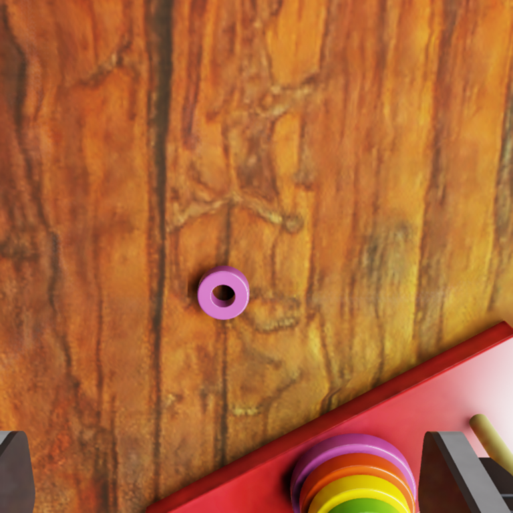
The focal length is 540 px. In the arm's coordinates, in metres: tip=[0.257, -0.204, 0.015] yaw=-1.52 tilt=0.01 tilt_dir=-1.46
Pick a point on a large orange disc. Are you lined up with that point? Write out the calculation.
Large orange disc: at (326, 473)
Spot straight below the gripper: (236, 298)
Error right in the picture ≈ 0.035 m
Error up in the picture ≈ -0.066 m
Picture right, in the arm's axes = (cos(yaw), sin(yaw)) = (cos(-1.52), sin(-1.52)) = (0.051, -0.999)
Picture up, in the arm's axes = (-sin(yaw), cos(yaw)) = (0.999, 0.051)
Move = error right × picture right + error up × picture up = 0.035 × (0.051, -0.999) + (-0.066) × (0.999, 0.051) = (-0.064, -0.038) m
Goal = tip + move = (0.257, -0.204) + (-0.064, -0.038) = (0.193, -0.242) m
Length of the move = √((-0.064)² + (-0.038)²) = 0.074 m
Lined up (within 0.02 m)? 0.074 ≥ 0.02, so no
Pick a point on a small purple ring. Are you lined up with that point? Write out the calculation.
Small purple ring: at (230, 310)
Spot straight below the gripper: (236, 298)
Error right in the picture ≈ -0.003 m
Error up in the picture ≈ -0.005 m
Picture right, in the arm's axes = (cos(yaw), sin(yaw)) = (cos(-1.52), sin(-1.52)) = (0.051, -0.999)
Picture up, in the arm's axes = (-sin(yaw), cos(yaw)) = (0.999, 0.051)
Move = error right × picture right + error up × picture up = -0.003 × (0.051, -0.999) + (-0.005) × (0.999, 0.051) = (-0.005, 0.003) m
Goal = tip + move = (0.257, -0.204) + (-0.005, 0.003) = (0.252, -0.201) m
Length of the move = √((-0.005)² + 0.003²) = 0.006 m
Lined up (within 0.02 m)? 0.006 < 0.02, so yes
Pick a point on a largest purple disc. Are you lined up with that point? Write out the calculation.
Largest purple disc: at (325, 452)
Spot straight below the gripper: (236, 298)
Error right in the picture ≈ 0.035 m
Error up in the picture ≈ -0.062 m
Picture right, in the arm's axes = (cos(yaw), sin(yaw)) = (cos(-1.52), sin(-1.52)) = (0.051, -0.999)
Picture up, in the arm's axes = (-sin(yaw), cos(yaw)) = (0.999, 0.051)
Move = error right × picture right + error up × picture up = 0.035 × (0.051, -0.999) + (-0.062) × (0.999, 0.051) = (-0.060, -0.038) m
Goal = tip + move = (0.257, -0.204) + (-0.060, -0.038) = (0.197, -0.242) m
Length of the move = √((-0.060)² + (-0.038)²) = 0.071 m
Lined up (within 0.02 m)? 0.071 ≥ 0.02, so no
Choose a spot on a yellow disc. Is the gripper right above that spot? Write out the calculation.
Yellow disc: at (386, 493)
Spot straight below the gripper: (236, 298)
Error right in the picture ≈ 0.056 m
Error up in the picture ≈ -0.067 m
Picture right, in the arm's axes = (cos(yaw), sin(yaw)) = (cos(-1.52), sin(-1.52)) = (0.051, -0.999)
Picture up, in the arm's axes = (-sin(yaw), cos(yaw)) = (0.999, 0.051)
Move = error right × picture right + error up × picture up = 0.056 × (0.051, -0.999) + (-0.067) × (0.999, 0.051) = (-0.064, -0.059) m
Goal = tip + move = (0.257, -0.204) + (-0.064, -0.059) = (0.193, -0.263) m
Length of the move = √((-0.064)² + (-0.059)²) = 0.087 m
Lined up (within 0.02 m)? 0.087 ≥ 0.02, so no
